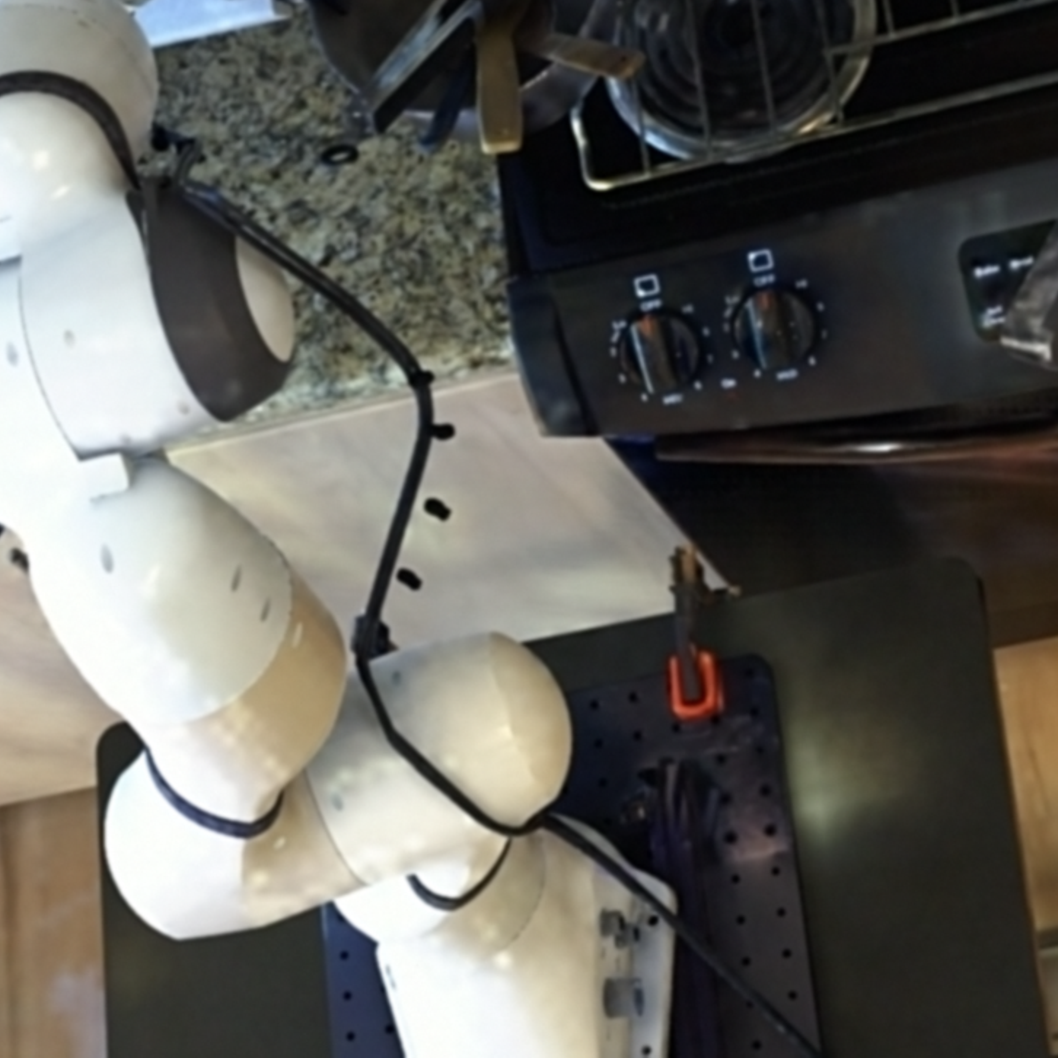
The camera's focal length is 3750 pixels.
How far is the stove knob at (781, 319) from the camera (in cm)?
242.1
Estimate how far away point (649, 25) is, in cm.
248.0
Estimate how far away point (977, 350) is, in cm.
237.4
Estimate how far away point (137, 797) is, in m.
1.947
